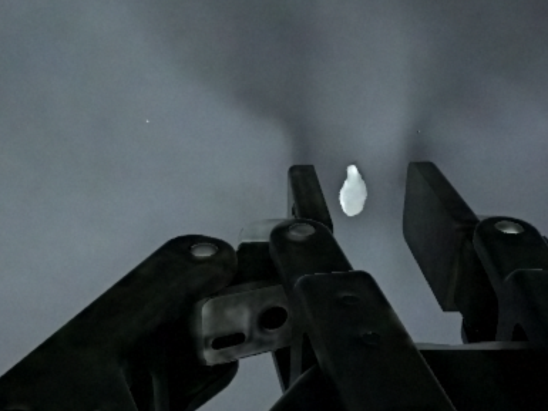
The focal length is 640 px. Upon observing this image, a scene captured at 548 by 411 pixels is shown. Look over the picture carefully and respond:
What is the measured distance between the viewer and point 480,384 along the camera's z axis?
3.46 inches

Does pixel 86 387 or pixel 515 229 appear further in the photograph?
pixel 515 229

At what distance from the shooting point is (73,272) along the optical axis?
18.4 centimetres

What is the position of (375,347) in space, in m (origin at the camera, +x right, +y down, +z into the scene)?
(0.013, 0.018, 0.083)

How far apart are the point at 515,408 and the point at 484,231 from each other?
0.147ft

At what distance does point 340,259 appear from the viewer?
111 mm

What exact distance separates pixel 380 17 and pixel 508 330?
0.09 m

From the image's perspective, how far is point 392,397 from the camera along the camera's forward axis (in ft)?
0.25

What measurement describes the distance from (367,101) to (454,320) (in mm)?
76

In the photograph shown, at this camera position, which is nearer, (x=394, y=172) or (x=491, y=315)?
(x=491, y=315)

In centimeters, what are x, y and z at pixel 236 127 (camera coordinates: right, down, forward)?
(-1.0, -2.1, 17.0)

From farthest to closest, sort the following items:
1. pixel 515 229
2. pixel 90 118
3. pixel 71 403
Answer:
1. pixel 90 118
2. pixel 515 229
3. pixel 71 403

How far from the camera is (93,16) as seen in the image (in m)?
0.15

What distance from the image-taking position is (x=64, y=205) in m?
0.17

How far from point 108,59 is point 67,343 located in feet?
0.30

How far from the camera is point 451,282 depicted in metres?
0.14

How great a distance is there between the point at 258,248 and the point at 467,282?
1.65 inches

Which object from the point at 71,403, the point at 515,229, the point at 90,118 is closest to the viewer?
the point at 71,403

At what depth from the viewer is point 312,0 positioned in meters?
0.16

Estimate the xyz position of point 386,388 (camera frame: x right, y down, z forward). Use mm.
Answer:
(13, 21, 76)

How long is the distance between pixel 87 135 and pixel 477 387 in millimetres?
119

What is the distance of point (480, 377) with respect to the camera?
8.9 cm
